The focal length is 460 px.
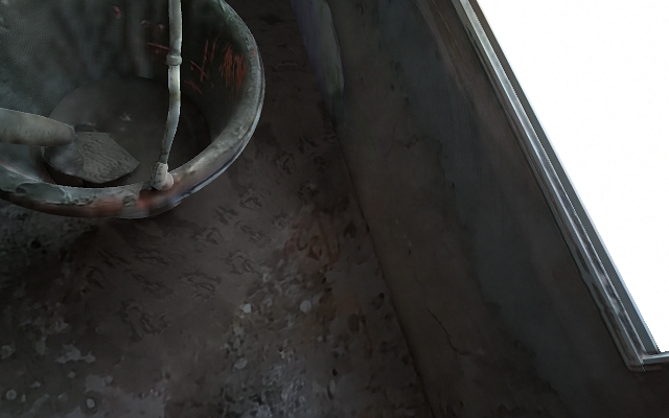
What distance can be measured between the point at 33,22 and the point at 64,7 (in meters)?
0.04

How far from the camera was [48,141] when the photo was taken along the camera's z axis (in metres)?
0.44

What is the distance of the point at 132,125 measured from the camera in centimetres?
58.8

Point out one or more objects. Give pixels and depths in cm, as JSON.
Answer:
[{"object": "trowel", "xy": [56, 138], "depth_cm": 44.3}]

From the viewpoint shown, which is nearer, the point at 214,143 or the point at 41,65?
the point at 214,143

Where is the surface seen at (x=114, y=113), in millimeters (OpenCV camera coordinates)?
(-282, -123, 588)

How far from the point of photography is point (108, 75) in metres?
0.59

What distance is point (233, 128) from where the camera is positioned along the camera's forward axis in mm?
445

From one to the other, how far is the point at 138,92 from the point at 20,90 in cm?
13.5

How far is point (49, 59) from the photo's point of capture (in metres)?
0.53

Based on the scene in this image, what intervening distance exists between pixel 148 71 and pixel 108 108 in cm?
7.0

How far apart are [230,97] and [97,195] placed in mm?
190

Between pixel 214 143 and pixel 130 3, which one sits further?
pixel 130 3

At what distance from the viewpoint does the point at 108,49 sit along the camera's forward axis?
56.5cm

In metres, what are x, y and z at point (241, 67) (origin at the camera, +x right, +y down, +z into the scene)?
(-0.098, -0.150, 0.486)

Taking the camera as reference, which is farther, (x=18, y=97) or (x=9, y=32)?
(x=18, y=97)

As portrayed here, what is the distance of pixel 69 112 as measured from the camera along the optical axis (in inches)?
22.44

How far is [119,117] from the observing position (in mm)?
587
